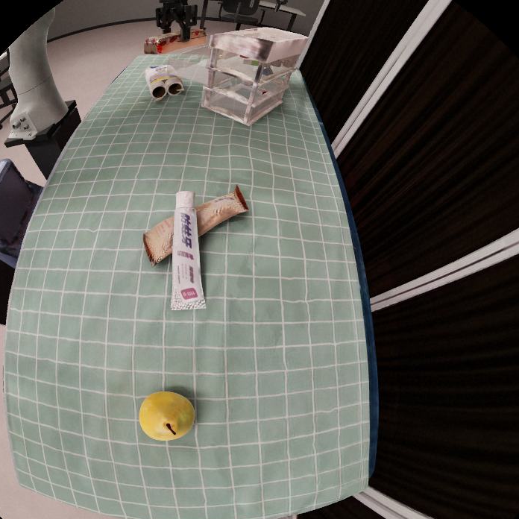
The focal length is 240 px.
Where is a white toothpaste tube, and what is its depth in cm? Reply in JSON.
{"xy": [188, 255], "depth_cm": 34.3}
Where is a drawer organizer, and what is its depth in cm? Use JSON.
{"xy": [231, 85], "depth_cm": 53.4}
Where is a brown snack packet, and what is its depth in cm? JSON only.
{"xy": [224, 207], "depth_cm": 38.0}
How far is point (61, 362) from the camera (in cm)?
28.0
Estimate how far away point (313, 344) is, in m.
0.391
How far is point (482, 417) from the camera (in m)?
0.224
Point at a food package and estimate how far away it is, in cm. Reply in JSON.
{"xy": [155, 46], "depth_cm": 30.5}
